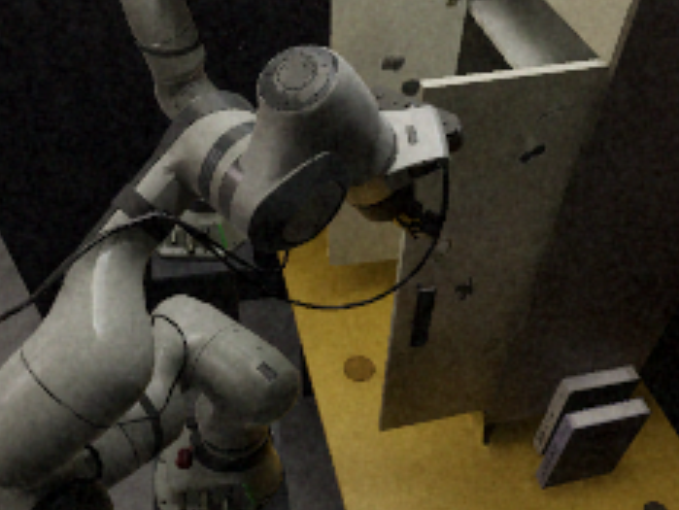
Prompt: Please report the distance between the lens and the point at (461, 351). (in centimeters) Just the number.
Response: 121.2

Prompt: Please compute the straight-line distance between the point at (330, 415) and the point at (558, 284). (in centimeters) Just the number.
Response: 65.3

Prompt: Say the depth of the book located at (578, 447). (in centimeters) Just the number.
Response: 129.0

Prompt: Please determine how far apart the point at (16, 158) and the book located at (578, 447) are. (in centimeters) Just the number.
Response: 182.5

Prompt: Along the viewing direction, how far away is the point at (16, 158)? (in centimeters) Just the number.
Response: 212.2

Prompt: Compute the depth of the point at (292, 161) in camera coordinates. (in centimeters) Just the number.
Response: 58.7

